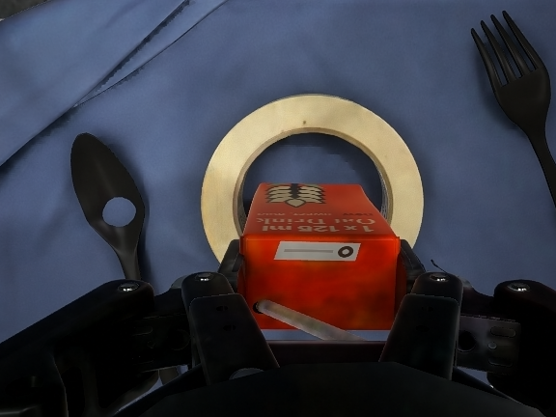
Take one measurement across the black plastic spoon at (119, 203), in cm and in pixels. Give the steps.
Real span: about 3.3 cm
Opposite edges: (86, 217), (140, 195)
Apparent span = sqrt((140 - 86)^2 + (217 - 195)^2) = 58 px
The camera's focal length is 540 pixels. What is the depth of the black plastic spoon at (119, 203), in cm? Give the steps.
Distance = focal length * real span / apparent span = 540 * 3.3 / 58 = 30.7 cm
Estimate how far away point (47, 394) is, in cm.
8.9
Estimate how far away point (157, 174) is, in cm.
29.1
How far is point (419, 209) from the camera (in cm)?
27.2
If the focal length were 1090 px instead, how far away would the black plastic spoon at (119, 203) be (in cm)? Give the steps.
Distance = focal length * real span / apparent span = 1090 * 3.3 / 58 = 62.0 cm
